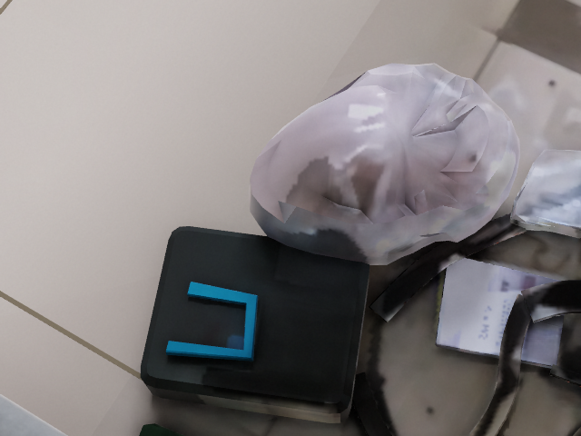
[request] camera to the surface at column 46, row 304 distance pls
a: 33.5 inches b: 156.3 inches c: 72.4 inches d: 15.5 inches
[reply] a
[request] distance from camera to the black case at column 227, row 330?
a: 8.2 inches b: 31.0 inches c: 4.2 inches d: 15.9 inches
[reply] b
[request] Check which of the translucent plastic bag at column 337, row 158 and the surface at column 215, row 166 is farther from the camera.
a: the surface at column 215, row 166 b: the translucent plastic bag at column 337, row 158
[reply] a
[request] Camera-to-surface at column 96, row 212 range?
a: 34.7 inches b: 20.0 inches
[reply] a
